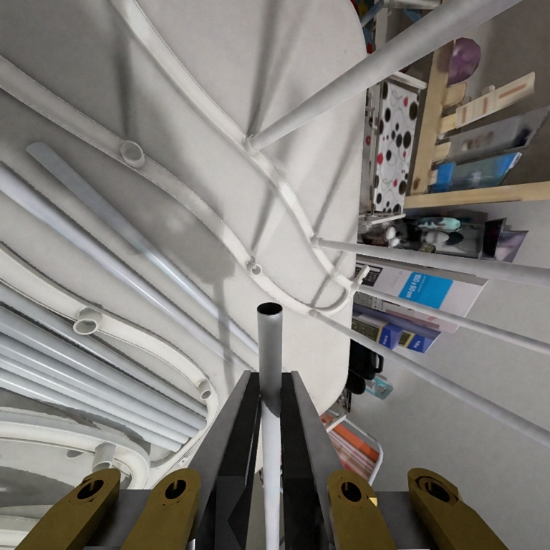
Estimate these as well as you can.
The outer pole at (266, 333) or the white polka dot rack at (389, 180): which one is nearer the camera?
The outer pole, it seems.

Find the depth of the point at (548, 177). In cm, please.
Maybe 67.8 cm.

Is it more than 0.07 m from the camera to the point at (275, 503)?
yes

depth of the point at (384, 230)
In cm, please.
Estimated at 107.3 cm.

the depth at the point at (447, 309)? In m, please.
Somewhere near 0.903 m.

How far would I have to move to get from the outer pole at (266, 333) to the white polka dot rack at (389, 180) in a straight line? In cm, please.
Around 83.0 cm.

